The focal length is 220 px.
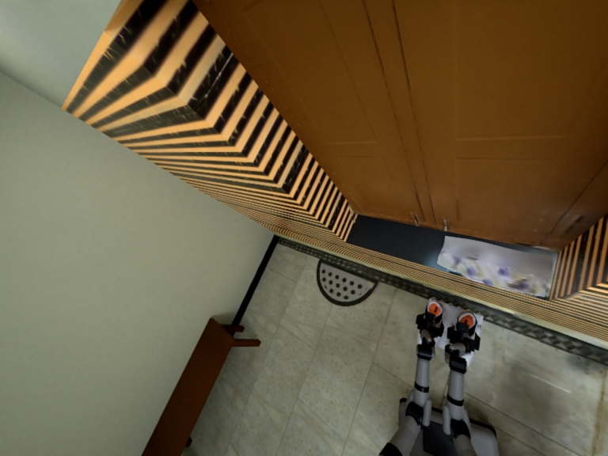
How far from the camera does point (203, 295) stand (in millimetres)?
2158

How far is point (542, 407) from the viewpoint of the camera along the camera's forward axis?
1.212 m

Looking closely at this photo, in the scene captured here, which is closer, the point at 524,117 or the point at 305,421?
the point at 524,117

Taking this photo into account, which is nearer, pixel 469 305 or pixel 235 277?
pixel 469 305

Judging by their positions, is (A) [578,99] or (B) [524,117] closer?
(A) [578,99]

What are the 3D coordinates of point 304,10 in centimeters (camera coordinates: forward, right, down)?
(47.2, 0.1, -45.9)

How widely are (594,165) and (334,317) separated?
1.809 meters

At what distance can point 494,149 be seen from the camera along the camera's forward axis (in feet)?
1.925

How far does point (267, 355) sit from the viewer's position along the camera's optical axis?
2.201 m

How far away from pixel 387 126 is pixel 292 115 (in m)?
0.339

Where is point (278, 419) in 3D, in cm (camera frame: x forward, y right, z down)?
(191.1, -22.0, 164.0)

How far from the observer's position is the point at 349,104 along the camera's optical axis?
0.656 metres

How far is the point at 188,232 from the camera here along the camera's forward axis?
192.8cm

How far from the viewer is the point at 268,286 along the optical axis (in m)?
2.542

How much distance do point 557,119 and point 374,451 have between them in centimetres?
201.8

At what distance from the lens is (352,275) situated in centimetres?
206.6

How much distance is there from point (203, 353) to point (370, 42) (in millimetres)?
2474

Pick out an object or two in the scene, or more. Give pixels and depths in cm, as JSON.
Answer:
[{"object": "floor mat", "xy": [345, 283], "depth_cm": 207.2}, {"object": "floral cloth", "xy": [485, 258], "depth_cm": 102.4}]
